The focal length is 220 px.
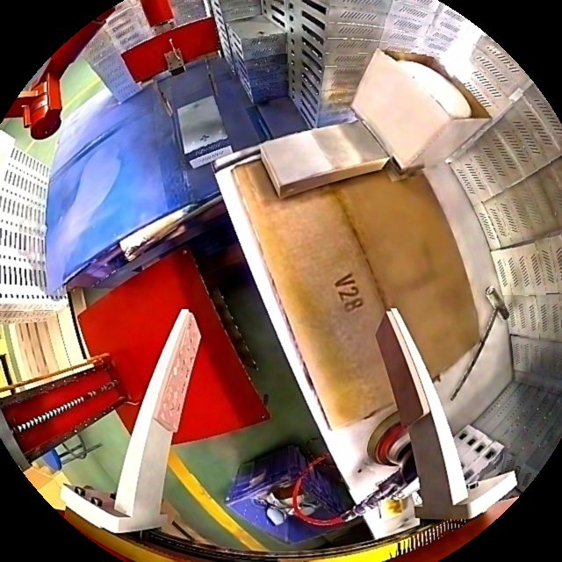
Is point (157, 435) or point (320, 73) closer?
point (157, 435)

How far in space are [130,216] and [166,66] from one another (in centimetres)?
33.1

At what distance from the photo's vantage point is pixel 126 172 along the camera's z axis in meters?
0.420

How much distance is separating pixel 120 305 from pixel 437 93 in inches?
35.48

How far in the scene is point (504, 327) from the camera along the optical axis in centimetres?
27.8

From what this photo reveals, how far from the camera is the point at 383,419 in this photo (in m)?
0.271

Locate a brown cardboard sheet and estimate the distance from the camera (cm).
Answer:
(372, 235), 28.5 cm

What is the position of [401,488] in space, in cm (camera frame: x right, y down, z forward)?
(16.9, 29.1, 17.8)

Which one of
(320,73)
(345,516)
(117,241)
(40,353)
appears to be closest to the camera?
(345,516)

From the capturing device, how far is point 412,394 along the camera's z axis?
0.069m

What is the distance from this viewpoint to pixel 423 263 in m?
0.282

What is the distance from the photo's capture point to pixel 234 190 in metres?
0.295

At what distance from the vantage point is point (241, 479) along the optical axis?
67.7cm

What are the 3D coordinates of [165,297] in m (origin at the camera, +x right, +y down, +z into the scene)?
(-0.336, 0.047, 0.585)

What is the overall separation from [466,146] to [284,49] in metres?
0.400

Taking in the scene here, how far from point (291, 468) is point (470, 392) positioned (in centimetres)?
68.7

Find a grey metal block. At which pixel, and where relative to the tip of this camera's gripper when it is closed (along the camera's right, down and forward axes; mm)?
[311, 157], offset (34, -182, 148)

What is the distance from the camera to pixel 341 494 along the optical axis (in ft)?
2.533

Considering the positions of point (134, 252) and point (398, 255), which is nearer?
point (398, 255)
